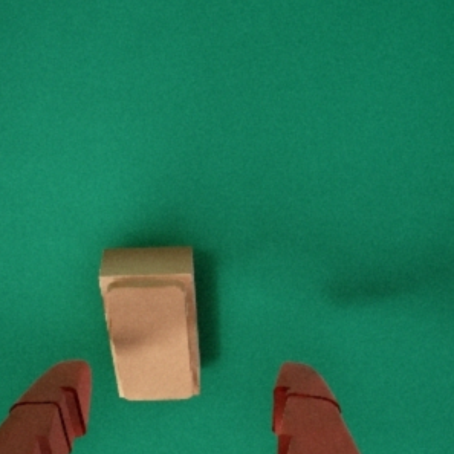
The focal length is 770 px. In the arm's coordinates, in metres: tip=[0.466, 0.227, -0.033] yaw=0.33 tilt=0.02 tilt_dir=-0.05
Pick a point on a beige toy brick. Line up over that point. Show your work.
Beige toy brick: pixel (156, 364)
Going straight down, the gripper lands at: (184, 344)
Offset right in the picture: about -0.005 m
Offset up in the picture: about -0.006 m
Picture right, in the arm's axes = (cos(yaw), sin(yaw)) = (cos(0.33), sin(0.33)) = (0.946, 0.324)
Picture up, in the arm's axes = (-sin(yaw), cos(yaw)) = (-0.324, 0.946)
Move = offset right * picture right + offset up * picture up = -0.005 * (0.946, 0.324) + (-0.006) * (-0.324, 0.946) = (-0.003, -0.007) m
Goal = tip + move = (0.466, 0.227) + (-0.003, -0.007) = (0.463, 0.220) m
Distance to move = sqrt((-0.003)^2 + (-0.007)^2) = 0.008 m
Lined up to begin with (within 0.02 m)? 0.008 < 0.02, so yes
